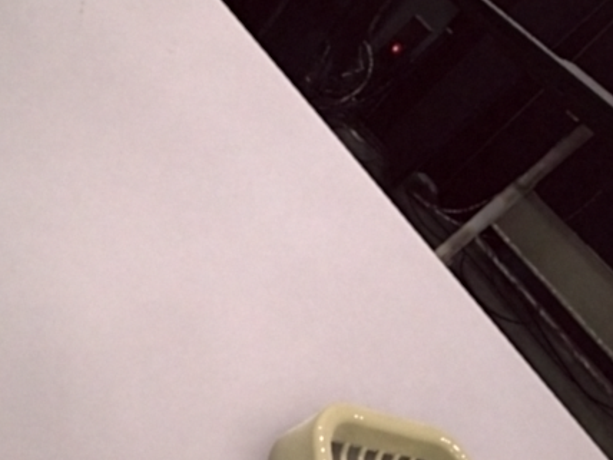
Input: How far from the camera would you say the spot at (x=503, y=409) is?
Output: 345 millimetres or so.
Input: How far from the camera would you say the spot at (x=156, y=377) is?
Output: 219 millimetres or so.
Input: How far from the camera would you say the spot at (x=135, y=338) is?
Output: 224 millimetres or so.
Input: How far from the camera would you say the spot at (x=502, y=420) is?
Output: 336 millimetres or so.
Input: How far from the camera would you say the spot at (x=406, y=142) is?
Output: 1963 millimetres or so.
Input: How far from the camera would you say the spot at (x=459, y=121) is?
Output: 1721 millimetres or so.
